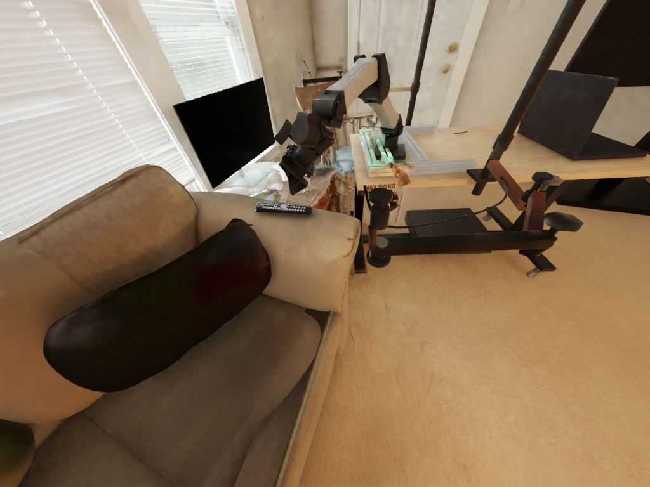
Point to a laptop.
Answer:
(554, 119)

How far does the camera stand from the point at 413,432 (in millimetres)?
804

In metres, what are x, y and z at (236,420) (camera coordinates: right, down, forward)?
(-0.239, 0.476, 0.537)

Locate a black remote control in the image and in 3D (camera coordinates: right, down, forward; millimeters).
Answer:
[265, 207], at (-218, -130, 724)

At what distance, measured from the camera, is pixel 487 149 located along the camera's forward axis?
3.073ft

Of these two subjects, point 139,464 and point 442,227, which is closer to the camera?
point 139,464

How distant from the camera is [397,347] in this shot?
1.022 m

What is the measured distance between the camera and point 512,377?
2.944 ft

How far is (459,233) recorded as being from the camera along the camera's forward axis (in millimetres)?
1251

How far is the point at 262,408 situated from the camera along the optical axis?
0.550 m

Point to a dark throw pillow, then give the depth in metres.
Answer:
(207, 284), 0.541 metres

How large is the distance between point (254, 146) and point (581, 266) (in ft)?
7.078

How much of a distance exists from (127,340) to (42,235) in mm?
365

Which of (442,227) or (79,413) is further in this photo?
(442,227)

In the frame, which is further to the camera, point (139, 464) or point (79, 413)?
point (79, 413)

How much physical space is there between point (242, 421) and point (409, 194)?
200.5cm

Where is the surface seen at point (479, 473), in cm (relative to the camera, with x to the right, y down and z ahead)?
(55.7, 83.0, 71.9)

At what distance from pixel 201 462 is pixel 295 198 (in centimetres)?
97.4

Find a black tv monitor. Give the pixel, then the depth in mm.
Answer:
[229,125], 986 mm

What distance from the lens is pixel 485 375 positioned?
910mm

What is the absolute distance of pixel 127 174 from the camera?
664 mm
